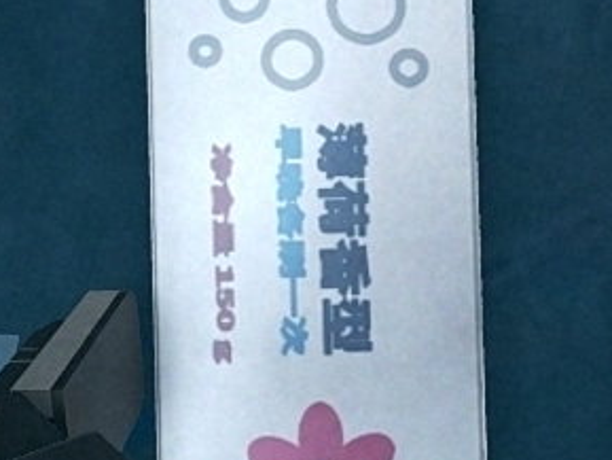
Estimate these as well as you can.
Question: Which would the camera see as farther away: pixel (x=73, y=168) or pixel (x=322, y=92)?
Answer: pixel (x=73, y=168)

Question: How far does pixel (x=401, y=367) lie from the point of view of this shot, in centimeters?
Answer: 14.8 cm

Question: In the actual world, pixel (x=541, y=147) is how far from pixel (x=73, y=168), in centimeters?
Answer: 10.2 cm

